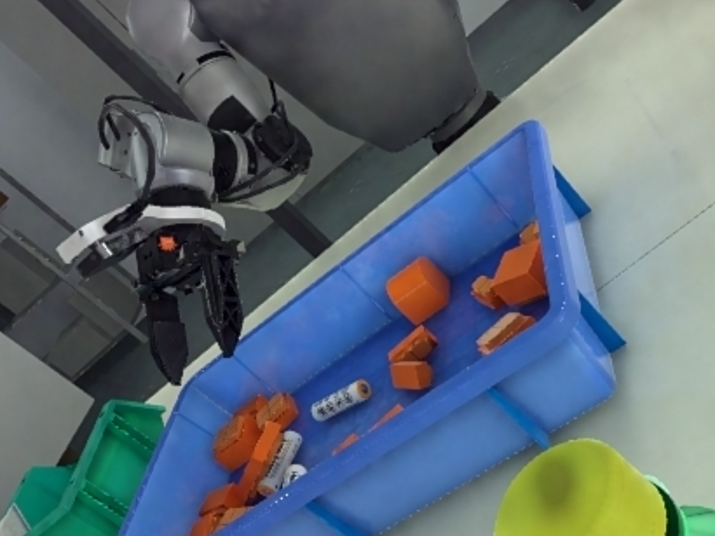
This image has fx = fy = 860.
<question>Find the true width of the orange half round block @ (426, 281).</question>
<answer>0.043 metres</answer>
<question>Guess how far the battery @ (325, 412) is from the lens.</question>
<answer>0.623 metres</answer>
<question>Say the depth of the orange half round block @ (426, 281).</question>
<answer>0.618 metres</answer>
